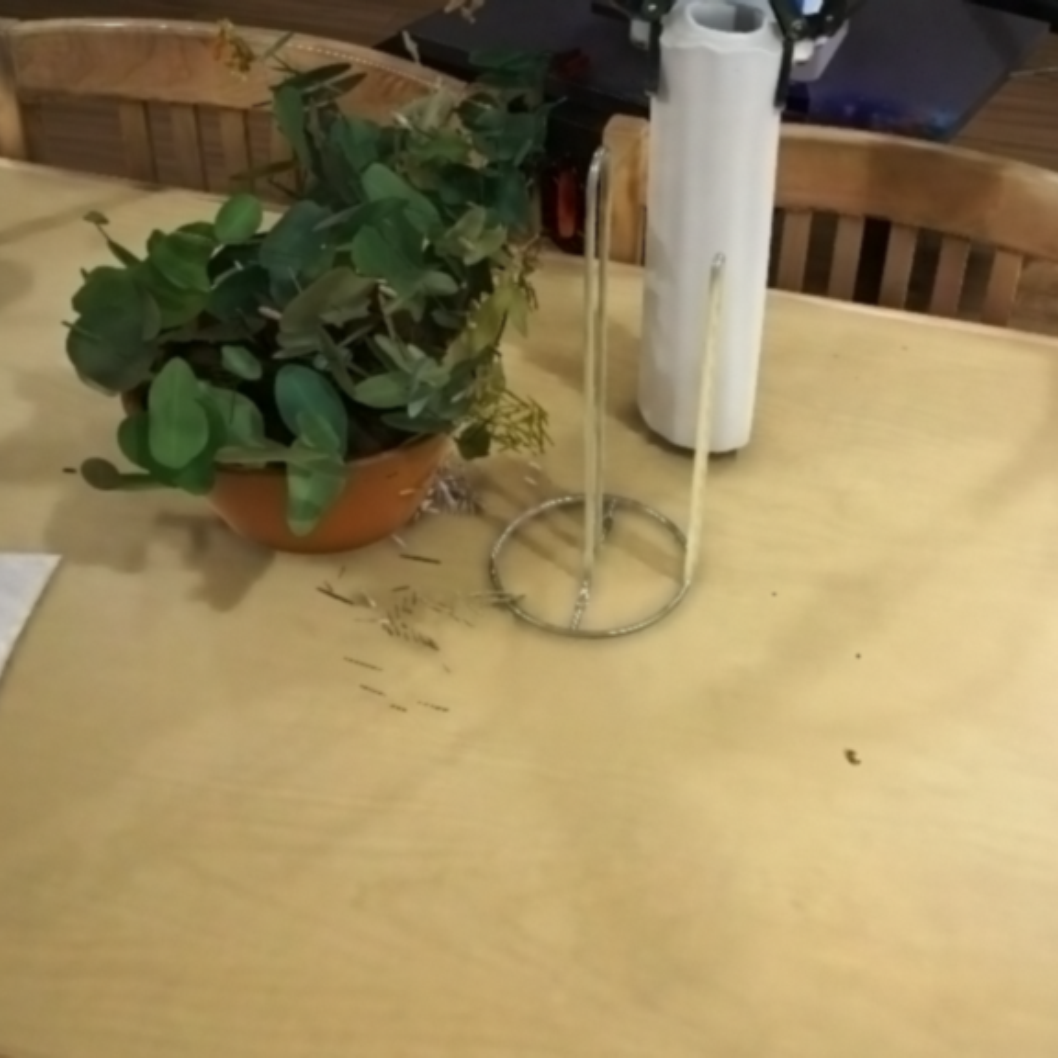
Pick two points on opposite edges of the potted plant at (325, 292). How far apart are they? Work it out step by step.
Real size ≈ 26.1 cm
Edges: (94, 268), (526, 314)
Size in pixels = √((526 − 94)² + (314 − 268)²) = 434 px
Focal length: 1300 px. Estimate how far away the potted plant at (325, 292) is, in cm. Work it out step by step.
Distance from the camera = focal length × real size / size in pixels = 1300 × 26.1 / 434 = 78.2 cm
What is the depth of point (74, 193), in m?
1.12
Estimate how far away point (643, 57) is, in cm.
129.9
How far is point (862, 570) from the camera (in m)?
0.84
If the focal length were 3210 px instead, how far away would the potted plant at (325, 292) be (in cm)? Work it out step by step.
Distance from the camera = focal length × real size / size in pixels = 3210 × 26.1 / 434 = 193.0 cm
